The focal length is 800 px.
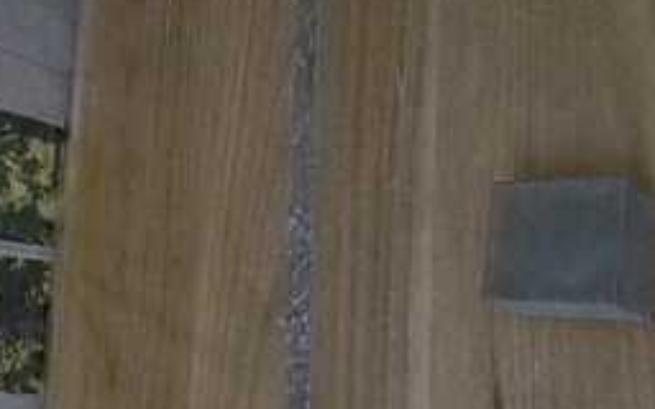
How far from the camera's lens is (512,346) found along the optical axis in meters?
0.409

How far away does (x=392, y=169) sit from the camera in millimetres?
475

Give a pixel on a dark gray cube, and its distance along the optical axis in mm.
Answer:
(592, 226), 348 mm

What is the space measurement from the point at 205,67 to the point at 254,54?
0.152 ft

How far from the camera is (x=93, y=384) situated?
58.4 centimetres

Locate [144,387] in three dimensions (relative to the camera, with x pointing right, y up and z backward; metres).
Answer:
(-0.131, -0.131, -0.551)

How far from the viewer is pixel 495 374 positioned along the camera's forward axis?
16.17 inches

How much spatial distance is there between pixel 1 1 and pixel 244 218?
307 mm

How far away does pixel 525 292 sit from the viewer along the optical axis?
1.168ft

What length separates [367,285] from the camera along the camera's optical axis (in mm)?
466

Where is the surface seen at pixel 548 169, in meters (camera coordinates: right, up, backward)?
(0.105, 0.015, -0.423)

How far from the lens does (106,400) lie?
572 mm

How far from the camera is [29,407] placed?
2.012ft
